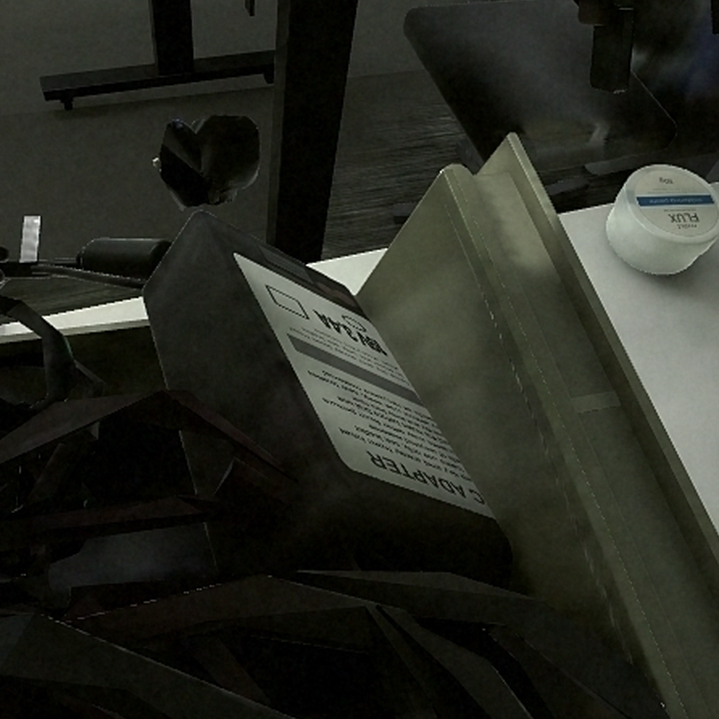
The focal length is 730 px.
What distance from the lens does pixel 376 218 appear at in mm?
1805

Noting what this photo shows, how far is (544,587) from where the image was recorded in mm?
130

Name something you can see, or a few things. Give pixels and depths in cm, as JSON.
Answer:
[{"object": "short white cylinder", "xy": [648, 237], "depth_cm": 36.1}, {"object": "grey bin", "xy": [615, 524], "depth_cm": 11.4}]

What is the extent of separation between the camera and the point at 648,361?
1.153 ft

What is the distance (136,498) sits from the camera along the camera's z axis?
0.238m

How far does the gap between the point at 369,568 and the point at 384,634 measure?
0.061ft

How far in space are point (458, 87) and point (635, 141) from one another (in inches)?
13.72

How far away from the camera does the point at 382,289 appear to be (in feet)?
0.655

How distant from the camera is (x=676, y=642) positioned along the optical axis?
0.106 metres

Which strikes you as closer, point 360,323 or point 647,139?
point 360,323

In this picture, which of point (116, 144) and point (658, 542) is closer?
point (658, 542)

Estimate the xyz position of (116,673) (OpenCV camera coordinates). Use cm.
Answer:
(-2.4, 3.1, 7.7)

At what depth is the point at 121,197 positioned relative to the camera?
1738mm

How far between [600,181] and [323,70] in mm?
1256

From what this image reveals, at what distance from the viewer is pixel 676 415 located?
337mm

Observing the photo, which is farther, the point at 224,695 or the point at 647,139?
the point at 647,139

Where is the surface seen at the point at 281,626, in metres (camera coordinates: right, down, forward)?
(-0.011, 0.036, 0.104)

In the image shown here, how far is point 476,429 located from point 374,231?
1665 millimetres
